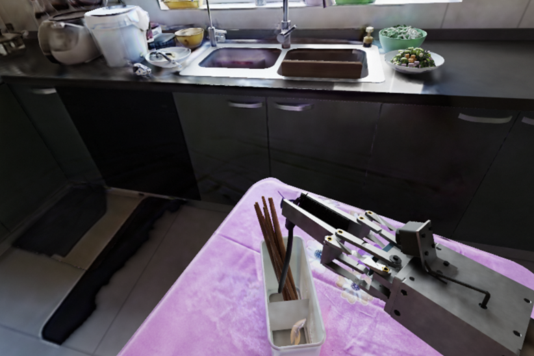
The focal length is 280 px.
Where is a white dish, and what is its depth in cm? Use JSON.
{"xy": [161, 56], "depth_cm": 137.3}
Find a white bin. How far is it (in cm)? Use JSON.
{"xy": [131, 43], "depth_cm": 129.3}
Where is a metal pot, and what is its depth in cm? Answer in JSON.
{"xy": [10, 42], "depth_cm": 155.0}
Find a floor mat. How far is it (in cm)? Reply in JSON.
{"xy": [61, 232], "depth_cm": 163.4}
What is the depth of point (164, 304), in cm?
53.1
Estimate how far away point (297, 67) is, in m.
1.076
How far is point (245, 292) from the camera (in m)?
0.539
